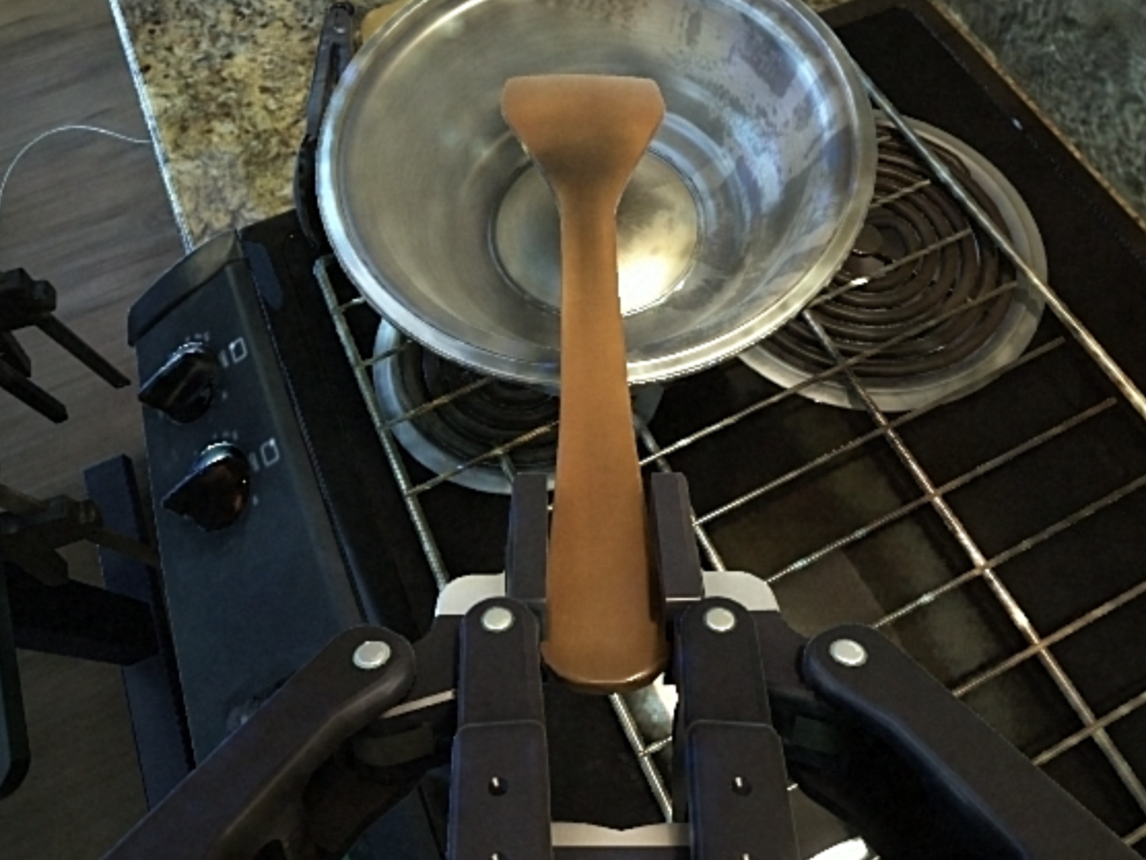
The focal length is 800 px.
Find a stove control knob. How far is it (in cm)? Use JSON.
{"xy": [198, 386], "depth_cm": 51.1}
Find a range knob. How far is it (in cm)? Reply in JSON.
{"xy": [209, 489], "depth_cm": 47.6}
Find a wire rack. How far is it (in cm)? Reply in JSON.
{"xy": [1122, 770], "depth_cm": 38.1}
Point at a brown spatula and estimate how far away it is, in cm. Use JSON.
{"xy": [594, 607], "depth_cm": 14.2}
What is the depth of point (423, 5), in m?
0.385
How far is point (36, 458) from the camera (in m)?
1.422
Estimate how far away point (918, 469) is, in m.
0.444
